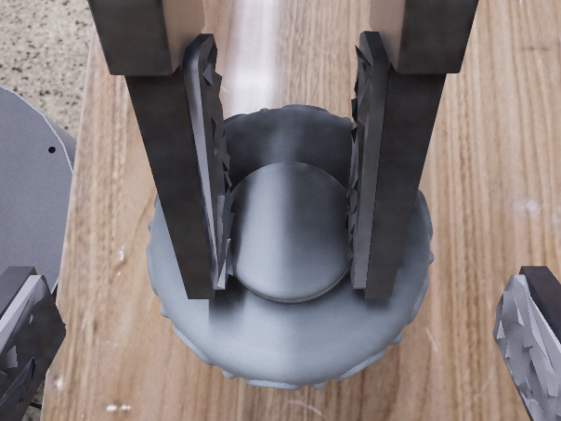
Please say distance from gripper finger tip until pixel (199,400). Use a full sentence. The gap from the gripper tips to pixel (199,400) is around 201 mm.
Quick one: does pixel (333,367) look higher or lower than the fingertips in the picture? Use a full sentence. In the picture, pixel (333,367) appears lower than the fingertips.
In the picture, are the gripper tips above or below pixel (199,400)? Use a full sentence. The gripper tips appear above pixel (199,400) in the picture.
